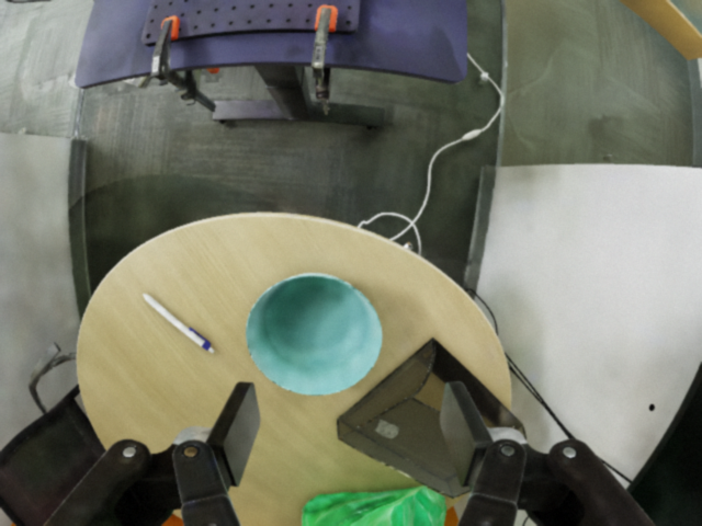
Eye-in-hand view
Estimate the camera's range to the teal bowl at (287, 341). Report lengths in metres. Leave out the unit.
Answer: 0.439
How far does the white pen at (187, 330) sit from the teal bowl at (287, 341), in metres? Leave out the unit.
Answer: 0.158
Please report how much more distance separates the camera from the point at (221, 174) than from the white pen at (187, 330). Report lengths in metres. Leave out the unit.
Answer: 0.649
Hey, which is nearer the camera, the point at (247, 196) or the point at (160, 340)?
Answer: point at (160, 340)
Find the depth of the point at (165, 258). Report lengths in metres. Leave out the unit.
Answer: 0.408
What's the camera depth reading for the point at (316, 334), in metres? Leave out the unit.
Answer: 0.442
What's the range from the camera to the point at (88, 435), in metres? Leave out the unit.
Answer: 0.704
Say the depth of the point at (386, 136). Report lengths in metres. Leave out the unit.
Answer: 1.084
